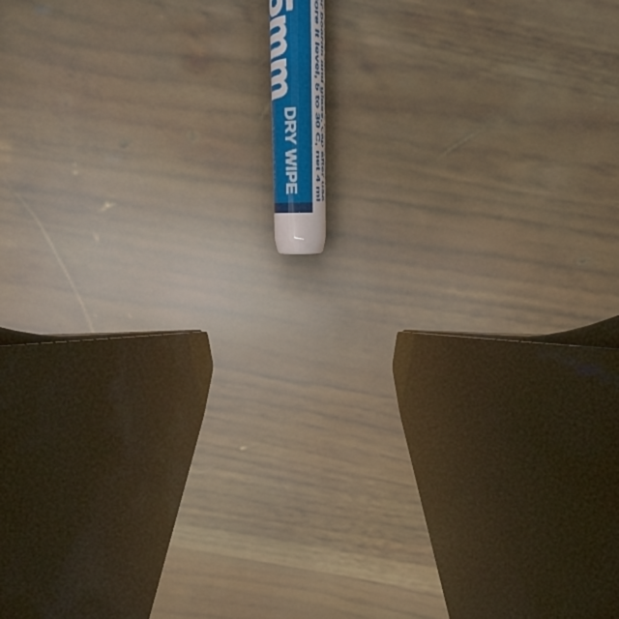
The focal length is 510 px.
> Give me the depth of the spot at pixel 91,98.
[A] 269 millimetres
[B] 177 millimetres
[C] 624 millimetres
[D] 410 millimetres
B
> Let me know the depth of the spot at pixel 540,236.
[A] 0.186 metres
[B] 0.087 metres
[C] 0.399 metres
A
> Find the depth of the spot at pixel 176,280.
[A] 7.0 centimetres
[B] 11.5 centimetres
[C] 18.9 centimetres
C
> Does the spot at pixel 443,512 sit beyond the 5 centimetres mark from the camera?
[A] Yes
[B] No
A
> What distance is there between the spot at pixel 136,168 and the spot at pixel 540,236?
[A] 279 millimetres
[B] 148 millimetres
B
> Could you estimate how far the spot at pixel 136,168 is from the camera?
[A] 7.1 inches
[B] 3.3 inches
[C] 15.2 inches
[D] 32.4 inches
A
